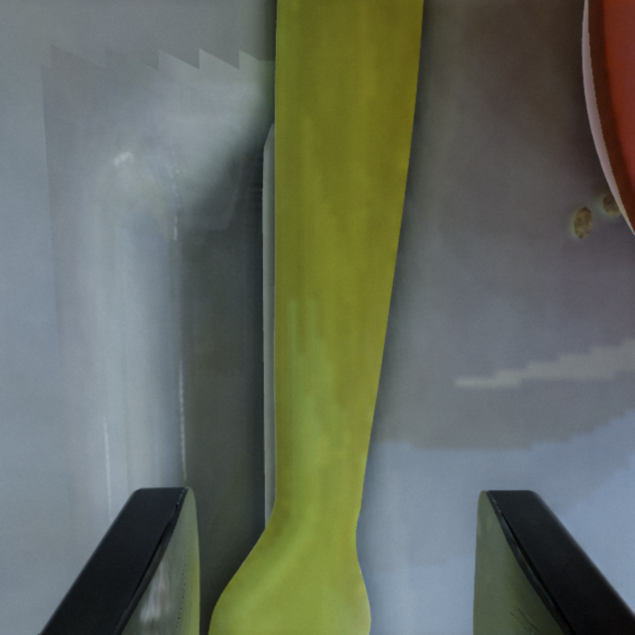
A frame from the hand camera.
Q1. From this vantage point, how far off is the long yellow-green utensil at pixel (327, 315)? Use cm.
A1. 11.2 centimetres

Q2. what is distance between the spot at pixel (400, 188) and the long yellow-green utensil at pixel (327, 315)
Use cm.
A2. 2.3 centimetres

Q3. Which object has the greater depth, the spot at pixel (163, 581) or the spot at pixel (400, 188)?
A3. The spot at pixel (400, 188)

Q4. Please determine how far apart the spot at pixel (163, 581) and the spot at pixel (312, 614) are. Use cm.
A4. 6.2 centimetres

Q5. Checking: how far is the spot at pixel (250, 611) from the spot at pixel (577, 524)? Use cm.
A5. 6.1 centimetres

